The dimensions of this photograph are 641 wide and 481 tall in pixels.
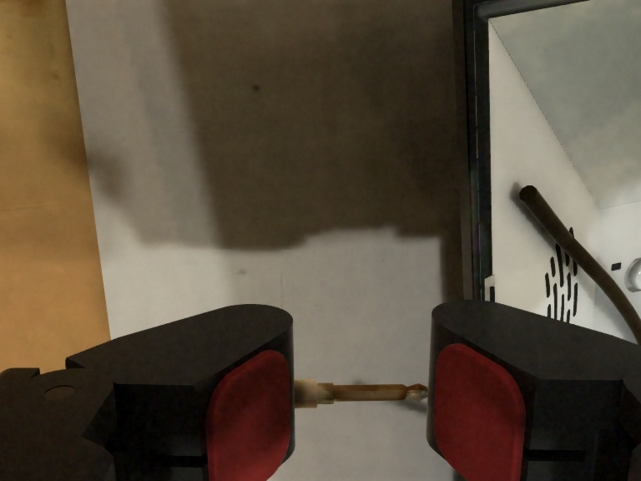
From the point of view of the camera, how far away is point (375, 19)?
0.829 ft

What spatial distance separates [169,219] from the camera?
272 millimetres

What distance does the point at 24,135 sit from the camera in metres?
0.248

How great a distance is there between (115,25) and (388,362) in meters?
0.205

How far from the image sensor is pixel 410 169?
28.2 cm

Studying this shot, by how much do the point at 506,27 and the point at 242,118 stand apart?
0.392 feet

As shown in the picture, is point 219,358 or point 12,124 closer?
point 219,358

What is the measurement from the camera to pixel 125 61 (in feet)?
0.794

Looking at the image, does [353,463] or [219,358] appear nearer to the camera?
[219,358]

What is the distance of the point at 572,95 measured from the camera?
201mm

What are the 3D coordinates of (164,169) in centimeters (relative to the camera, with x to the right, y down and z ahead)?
(-6.6, -3.0, 26.2)

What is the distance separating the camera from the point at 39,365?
291mm

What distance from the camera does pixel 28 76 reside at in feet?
0.785

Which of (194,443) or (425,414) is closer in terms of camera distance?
(194,443)

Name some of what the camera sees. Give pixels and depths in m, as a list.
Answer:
- television back cabinet (469, 43): 0.171 m
- small brown rod (323, 392): 0.183 m

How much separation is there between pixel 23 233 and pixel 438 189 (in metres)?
0.184

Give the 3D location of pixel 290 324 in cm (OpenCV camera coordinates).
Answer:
(-0.8, 2.2, 16.4)

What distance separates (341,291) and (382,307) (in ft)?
0.078
